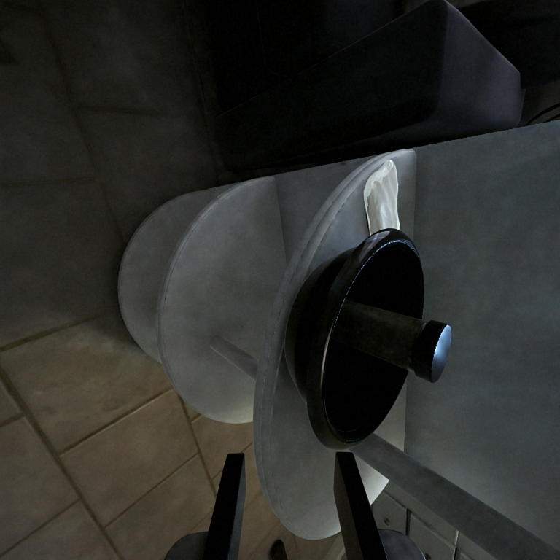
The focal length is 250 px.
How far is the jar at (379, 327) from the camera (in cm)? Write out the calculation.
Physical size: about 3.9 cm
Edge pixels: (372, 355), (385, 310)
Apparent size = sqrt((385 - 372)^2 + (355 - 310)^2) = 47 px
Distance from the camera = focal length * physical size / apparent size = 250 * 3.9 / 47 = 20.7 cm
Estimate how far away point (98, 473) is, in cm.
70.1
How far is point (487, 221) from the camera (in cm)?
28.8
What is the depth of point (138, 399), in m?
0.74
